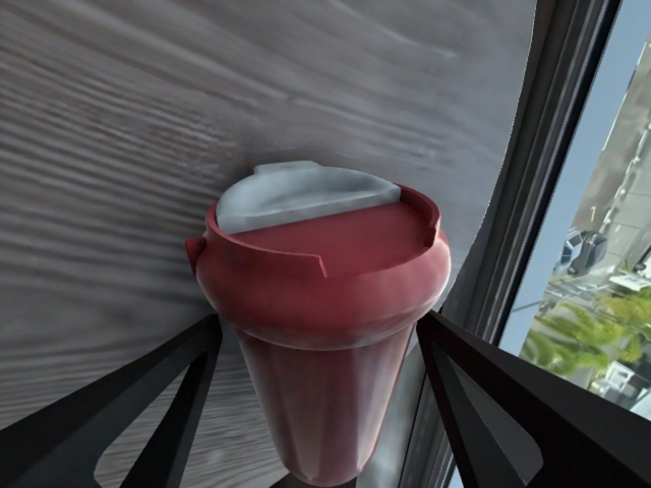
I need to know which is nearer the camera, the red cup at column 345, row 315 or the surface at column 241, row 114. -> the red cup at column 345, row 315
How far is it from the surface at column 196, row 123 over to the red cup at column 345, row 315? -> approximately 10.1 cm
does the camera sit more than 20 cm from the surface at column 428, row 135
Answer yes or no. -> no
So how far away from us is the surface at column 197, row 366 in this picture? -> approximately 9.8 cm
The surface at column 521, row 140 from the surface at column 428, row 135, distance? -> approximately 18.5 cm
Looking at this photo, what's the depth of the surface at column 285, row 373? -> approximately 7.5 cm
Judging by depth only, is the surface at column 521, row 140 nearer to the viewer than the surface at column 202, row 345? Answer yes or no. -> no
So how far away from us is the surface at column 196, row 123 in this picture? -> approximately 10.4 cm
